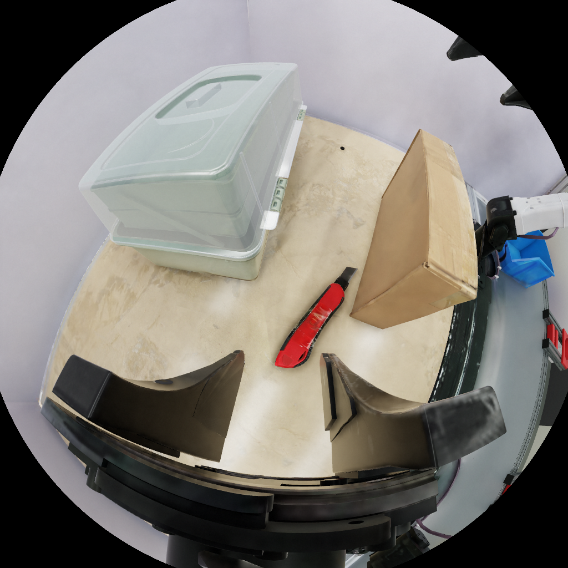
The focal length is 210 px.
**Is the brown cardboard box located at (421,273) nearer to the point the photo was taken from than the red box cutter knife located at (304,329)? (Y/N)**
Y

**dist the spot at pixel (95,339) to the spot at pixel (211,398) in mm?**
376 mm

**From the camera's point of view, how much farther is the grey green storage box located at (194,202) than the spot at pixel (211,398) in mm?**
59 mm

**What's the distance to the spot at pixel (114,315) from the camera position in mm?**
290 mm

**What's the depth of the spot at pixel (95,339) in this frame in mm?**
273 mm

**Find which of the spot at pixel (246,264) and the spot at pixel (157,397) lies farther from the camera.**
the spot at pixel (246,264)

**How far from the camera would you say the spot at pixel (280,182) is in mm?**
240 mm

